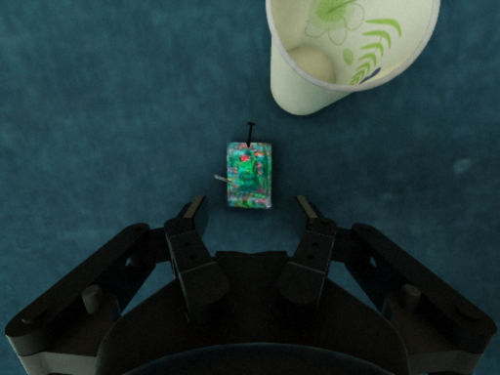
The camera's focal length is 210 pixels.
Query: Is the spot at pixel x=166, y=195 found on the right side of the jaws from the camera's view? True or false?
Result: False
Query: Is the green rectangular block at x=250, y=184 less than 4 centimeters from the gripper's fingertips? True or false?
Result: True
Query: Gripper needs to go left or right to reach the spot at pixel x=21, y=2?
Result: Left for the spot at pixel x=21, y=2.
